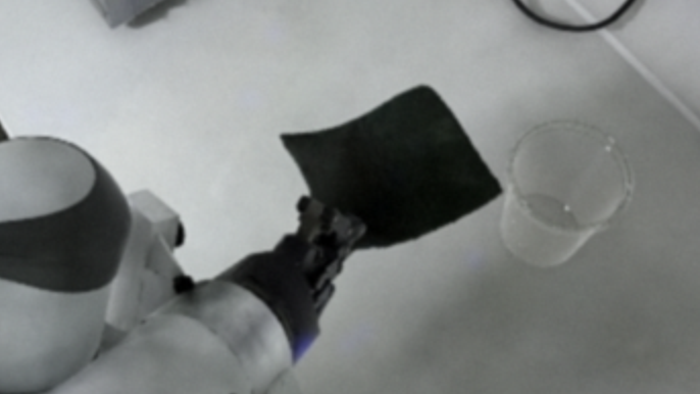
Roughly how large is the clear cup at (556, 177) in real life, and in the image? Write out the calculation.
Physical span: about 10.8 cm
Edges: (532, 124), (585, 240)
Span in pixels = sqrt((585 - 532)^2 + (240 - 124)^2) = 128 px
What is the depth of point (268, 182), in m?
0.966
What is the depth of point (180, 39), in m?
1.055
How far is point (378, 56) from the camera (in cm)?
103.1
